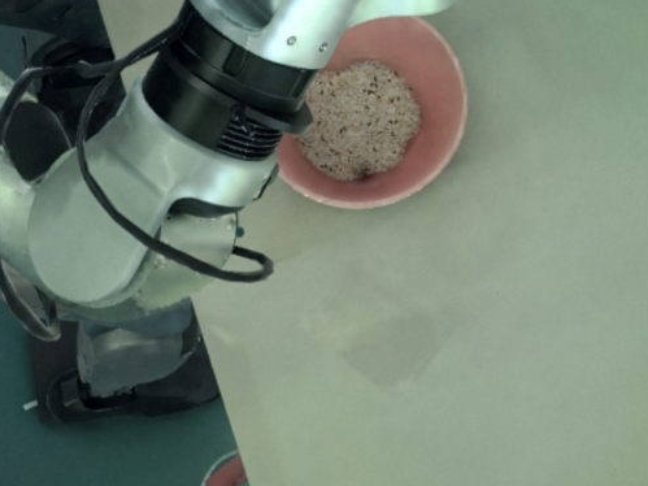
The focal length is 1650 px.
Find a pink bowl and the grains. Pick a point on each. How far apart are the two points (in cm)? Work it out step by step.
Pink bowl: pixel (434, 135), depth ≈ 103.2 cm
Grains: pixel (348, 143), depth ≈ 103.8 cm
Difference in the image plane ≈ 5.4 cm
Depth difference = 103.8 - 103.2 = 0.6 cm
Total distance = √(difference in the image plane² + depth difference²) = √(5.4² + 0.6²) = 5.4 cm
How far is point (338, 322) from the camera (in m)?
1.02
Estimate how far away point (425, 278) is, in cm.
103.0
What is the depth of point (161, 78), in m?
0.62
